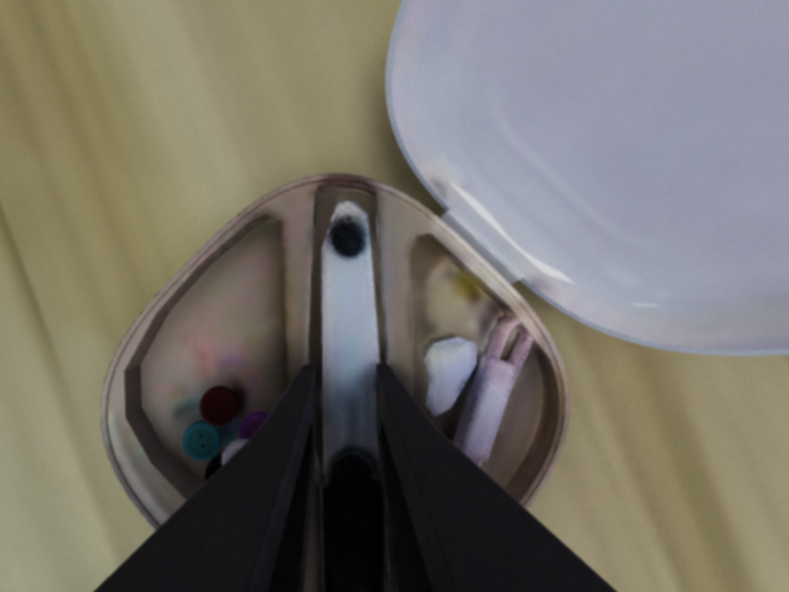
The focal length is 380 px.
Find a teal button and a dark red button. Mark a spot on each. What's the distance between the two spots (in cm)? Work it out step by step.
Teal button: at (195, 438), depth ≈ 11.0 cm
Dark red button: at (225, 414), depth ≈ 11.1 cm
Gap across the image ≈ 1.1 cm
Depth gap = 11.1 - 11.0 = 0.1 cm
Distance = √(gap across the image² + depth gap²) = √(1.1² + 0.1²) = 1.1 cm
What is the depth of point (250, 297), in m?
0.115
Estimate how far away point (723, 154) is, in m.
0.077
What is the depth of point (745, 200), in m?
0.080
